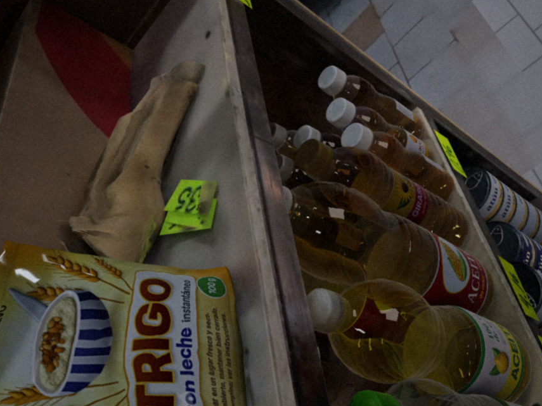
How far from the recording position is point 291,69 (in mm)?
675

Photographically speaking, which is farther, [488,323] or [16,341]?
[488,323]

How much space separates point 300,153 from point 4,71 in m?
0.274

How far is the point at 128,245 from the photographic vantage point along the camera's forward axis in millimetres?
365

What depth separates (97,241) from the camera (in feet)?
1.188

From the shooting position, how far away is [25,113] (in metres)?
0.428

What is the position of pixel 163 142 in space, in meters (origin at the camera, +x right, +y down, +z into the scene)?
(-0.081, -0.045, 0.408)

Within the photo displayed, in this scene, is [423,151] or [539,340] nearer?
[539,340]

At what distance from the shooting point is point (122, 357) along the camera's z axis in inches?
9.35

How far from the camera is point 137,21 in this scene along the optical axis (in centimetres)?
59.6

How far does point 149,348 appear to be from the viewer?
0.242 meters

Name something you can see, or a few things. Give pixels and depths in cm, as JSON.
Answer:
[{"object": "loose yellow price tags", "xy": [194, 215], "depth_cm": 34.8}]

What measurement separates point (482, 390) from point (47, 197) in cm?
37.3

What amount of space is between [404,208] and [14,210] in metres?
0.338

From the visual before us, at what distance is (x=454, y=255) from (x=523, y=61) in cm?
131.4

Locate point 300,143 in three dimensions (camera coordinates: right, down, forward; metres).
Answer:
(0.033, -0.067, 0.611)

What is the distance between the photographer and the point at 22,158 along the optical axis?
400 mm
